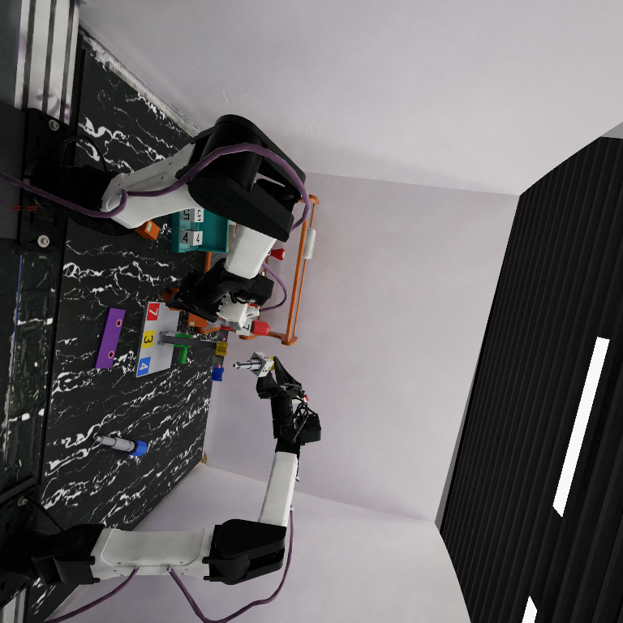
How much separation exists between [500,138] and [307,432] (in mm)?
854

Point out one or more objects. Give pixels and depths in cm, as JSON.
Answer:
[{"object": "blue-headed rod", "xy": [121, 444], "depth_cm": 81.4}, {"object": "sign board", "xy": [116, 315], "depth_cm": 74.6}]

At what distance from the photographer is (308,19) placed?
52.9 cm

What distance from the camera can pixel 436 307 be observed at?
1.196 metres

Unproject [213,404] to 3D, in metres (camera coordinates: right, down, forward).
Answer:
(-0.396, 0.376, 1.398)

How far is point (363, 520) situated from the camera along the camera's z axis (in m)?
1.209

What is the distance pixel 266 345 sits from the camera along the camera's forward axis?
132.0 centimetres

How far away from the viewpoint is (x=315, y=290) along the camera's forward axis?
4.143ft

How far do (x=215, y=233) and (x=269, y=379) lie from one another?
0.454 meters

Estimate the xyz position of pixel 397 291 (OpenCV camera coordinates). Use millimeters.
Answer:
(304, -70, 1213)

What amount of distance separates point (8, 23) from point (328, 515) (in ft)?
4.595

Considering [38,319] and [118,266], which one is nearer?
[38,319]

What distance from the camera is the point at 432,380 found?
122.2 cm

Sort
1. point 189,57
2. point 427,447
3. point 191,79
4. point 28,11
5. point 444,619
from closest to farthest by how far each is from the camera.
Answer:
1. point 28,11
2. point 189,57
3. point 191,79
4. point 444,619
5. point 427,447

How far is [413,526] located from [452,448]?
304mm

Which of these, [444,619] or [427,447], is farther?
[427,447]

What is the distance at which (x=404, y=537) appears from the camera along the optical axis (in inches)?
44.57

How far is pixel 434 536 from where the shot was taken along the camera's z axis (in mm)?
1165
